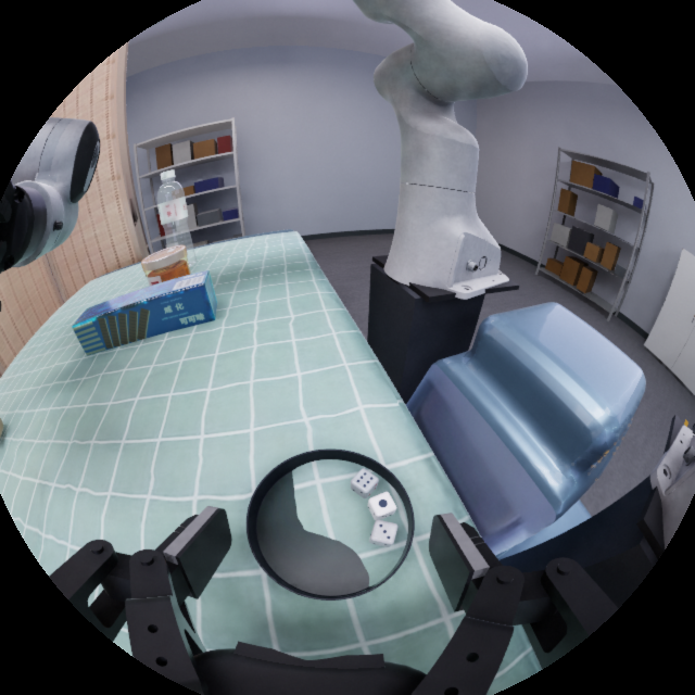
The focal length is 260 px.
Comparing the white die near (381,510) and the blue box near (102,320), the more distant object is the blue box.
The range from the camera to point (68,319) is 315 mm.
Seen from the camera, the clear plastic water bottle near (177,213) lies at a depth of 382 mm.
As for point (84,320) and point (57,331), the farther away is point (57,331).
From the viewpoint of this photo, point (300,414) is 174 mm away.
